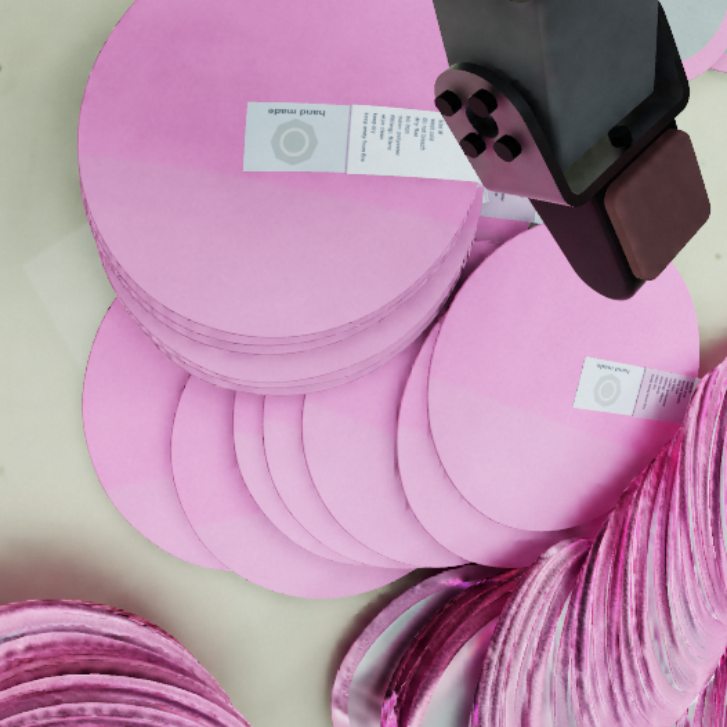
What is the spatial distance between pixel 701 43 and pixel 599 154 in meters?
0.295

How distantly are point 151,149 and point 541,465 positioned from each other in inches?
9.22

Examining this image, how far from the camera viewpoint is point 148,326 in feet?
0.854

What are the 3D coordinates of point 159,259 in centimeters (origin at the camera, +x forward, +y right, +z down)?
(24.7, -7.9, -4.1)

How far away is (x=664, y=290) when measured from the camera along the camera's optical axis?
32.2 cm

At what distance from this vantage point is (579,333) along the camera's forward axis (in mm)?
314

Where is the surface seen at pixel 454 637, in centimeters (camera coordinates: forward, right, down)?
(29.4, 4.0, 13.0)

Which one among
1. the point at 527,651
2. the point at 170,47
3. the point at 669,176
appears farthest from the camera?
the point at 527,651

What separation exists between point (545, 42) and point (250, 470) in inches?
9.88

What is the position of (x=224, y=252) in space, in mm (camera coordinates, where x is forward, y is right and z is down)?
(253, -54, -44)

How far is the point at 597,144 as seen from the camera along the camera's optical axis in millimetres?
103

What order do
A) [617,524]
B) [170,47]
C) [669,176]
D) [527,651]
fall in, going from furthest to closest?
[617,524] > [527,651] > [170,47] > [669,176]

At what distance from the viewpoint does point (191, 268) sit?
251 mm

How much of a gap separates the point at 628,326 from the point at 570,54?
0.868 feet

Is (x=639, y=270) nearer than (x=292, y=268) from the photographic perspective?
Yes

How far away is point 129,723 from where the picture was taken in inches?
8.44

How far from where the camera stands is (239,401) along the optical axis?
0.292 meters

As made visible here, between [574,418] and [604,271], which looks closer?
[604,271]

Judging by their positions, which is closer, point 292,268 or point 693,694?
point 292,268

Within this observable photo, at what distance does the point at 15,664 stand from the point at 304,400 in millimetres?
167

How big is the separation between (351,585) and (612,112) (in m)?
0.291

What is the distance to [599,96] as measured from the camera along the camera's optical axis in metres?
0.091

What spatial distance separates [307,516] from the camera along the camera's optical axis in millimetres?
309
